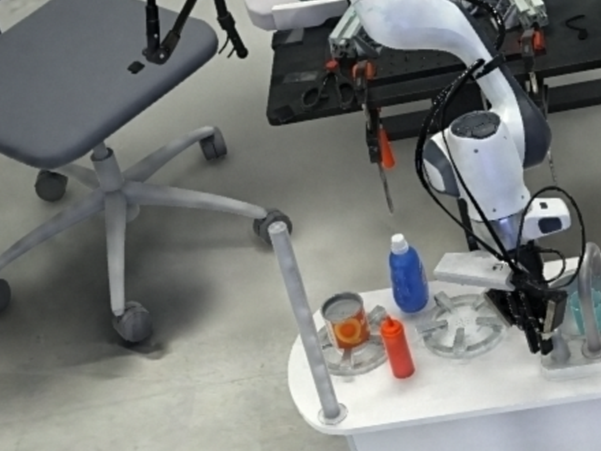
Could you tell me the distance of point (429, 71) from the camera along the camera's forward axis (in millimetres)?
2848

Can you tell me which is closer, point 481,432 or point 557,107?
point 481,432

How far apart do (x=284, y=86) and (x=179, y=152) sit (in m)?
1.039

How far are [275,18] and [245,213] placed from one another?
757 millimetres

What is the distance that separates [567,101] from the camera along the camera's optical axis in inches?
153.03

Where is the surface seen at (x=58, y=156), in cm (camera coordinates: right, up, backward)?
(-45.1, 12.8, -339.7)

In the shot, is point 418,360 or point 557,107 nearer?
point 418,360

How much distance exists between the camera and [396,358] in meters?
2.679

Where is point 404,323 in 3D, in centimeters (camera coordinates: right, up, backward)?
(15.9, -14.9, -280.2)

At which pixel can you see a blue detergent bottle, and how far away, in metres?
[406, 294], 2.777 metres

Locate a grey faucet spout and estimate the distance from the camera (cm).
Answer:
(585, 295), 255.9 cm

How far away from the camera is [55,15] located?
378.0 centimetres

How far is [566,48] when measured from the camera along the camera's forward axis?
2.818 m

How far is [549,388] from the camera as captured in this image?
2.614m

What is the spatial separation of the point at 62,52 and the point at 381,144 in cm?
99.8

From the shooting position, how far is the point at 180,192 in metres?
3.770

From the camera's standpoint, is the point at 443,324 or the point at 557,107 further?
the point at 557,107

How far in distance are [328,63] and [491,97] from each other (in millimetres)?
409

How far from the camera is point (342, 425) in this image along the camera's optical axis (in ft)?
8.721
